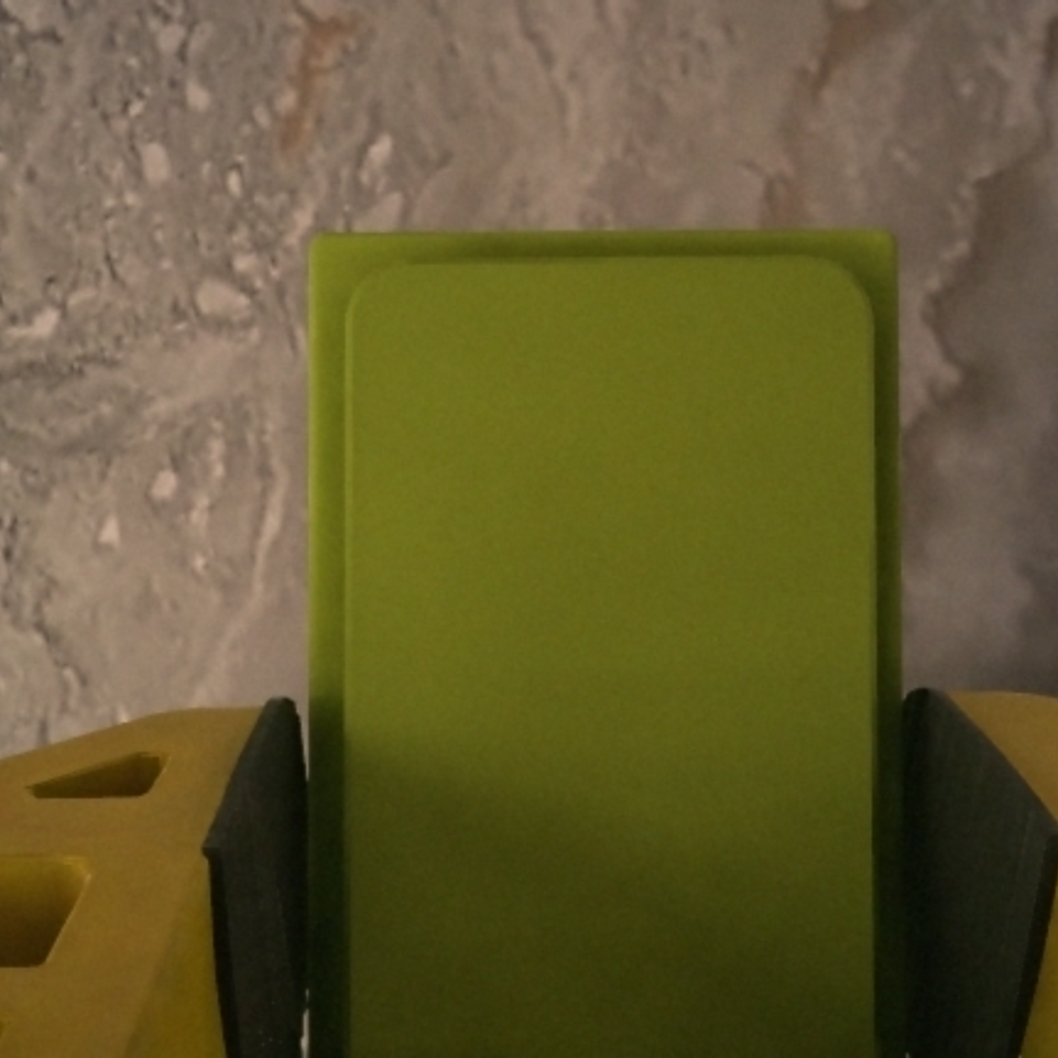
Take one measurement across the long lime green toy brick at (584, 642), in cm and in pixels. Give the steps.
Actual size ≈ 3.1 cm
Edge pixels: (309, 642), (901, 642)
Size in pixels = 901 - 309 = 592 px
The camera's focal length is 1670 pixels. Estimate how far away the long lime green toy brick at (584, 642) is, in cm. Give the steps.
Depth = focal length × actual size / size in pixels = 1670 × 3.1 / 592 = 8.7 cm
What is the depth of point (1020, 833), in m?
0.07
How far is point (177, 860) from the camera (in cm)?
6.7
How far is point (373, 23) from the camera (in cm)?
15.8
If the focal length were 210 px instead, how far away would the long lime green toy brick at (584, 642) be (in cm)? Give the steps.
Depth = focal length × actual size / size in pixels = 210 × 3.1 / 592 = 1.1 cm
